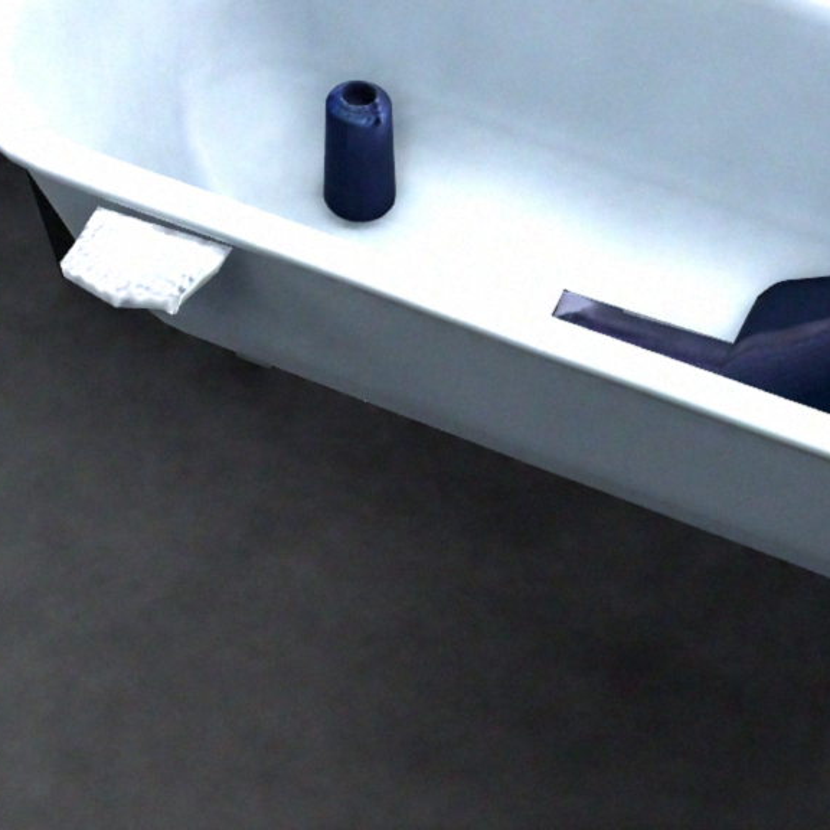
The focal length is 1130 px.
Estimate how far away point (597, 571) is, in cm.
121.1
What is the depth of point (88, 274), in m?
0.570
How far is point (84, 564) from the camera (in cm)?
116.5
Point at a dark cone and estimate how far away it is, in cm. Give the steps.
Position in the image: (353, 121)
Endpoints: (359, 80), (359, 221)
Span in pixels = 221 - 80 = 141 px
Physical span ≈ 10.5 cm
Depth = focal length × physical span / span in pixels = 1130 × 10.5 / 141 = 84.1 cm
